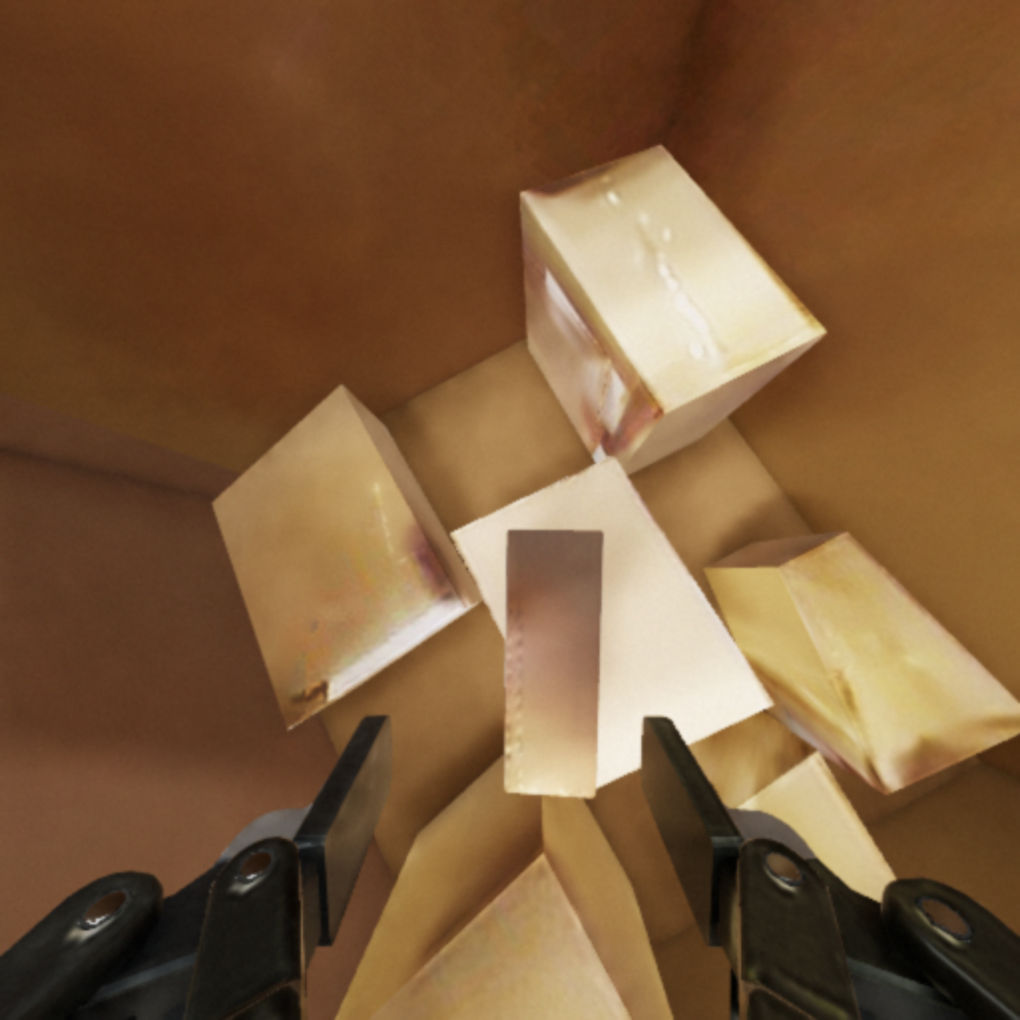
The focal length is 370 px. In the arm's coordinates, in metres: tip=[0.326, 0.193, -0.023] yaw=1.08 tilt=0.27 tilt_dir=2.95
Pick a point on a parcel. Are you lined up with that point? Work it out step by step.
Parcel: at (562, 750)
Going straight down, the gripper lands at: (524, 671)
Offset right in the picture ≈ 0.018 m
Offset up in the picture ≈ -0.037 m
Picture right, in the arm's axes = (cos(yaw), sin(yaw)) = (cos(1.08), sin(1.08)) = (0.471, 0.882)
Picture up, in the arm's axes = (-sin(yaw), cos(yaw)) = (-0.882, 0.471)
Move = offset right × picture right + offset up × picture up = 0.018 × (0.471, 0.882) + (-0.037) × (-0.882, 0.471) = (0.041, -0.002) m
Goal = tip + move = (0.326, 0.193) + (0.041, -0.002) = (0.367, 0.191) m
Distance to move = √(0.041² + (-0.002)²) = 0.041 m
Lined up (within 0.02 m)? 0.041 ≥ 0.02, so no
